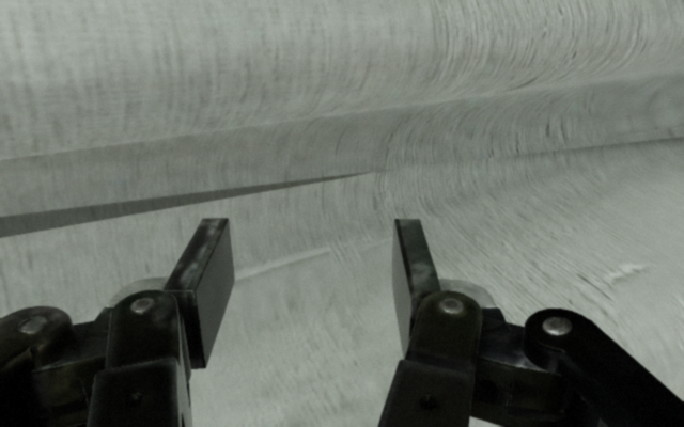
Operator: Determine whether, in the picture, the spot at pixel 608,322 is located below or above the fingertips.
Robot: Below
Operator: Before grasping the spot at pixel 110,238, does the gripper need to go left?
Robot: Yes
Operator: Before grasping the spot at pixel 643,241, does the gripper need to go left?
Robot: No
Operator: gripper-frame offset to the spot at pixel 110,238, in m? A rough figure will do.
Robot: left: 0.11, then down: 0.05, then forward: 0.10
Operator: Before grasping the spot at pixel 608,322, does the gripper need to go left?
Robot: No
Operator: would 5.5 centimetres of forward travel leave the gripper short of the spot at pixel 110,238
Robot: Yes
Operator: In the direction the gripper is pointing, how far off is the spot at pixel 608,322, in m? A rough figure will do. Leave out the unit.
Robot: 0.11
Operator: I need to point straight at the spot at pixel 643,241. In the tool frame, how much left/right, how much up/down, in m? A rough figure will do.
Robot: right: 0.21, then down: 0.10
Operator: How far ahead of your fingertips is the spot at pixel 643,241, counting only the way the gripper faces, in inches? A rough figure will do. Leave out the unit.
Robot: 7
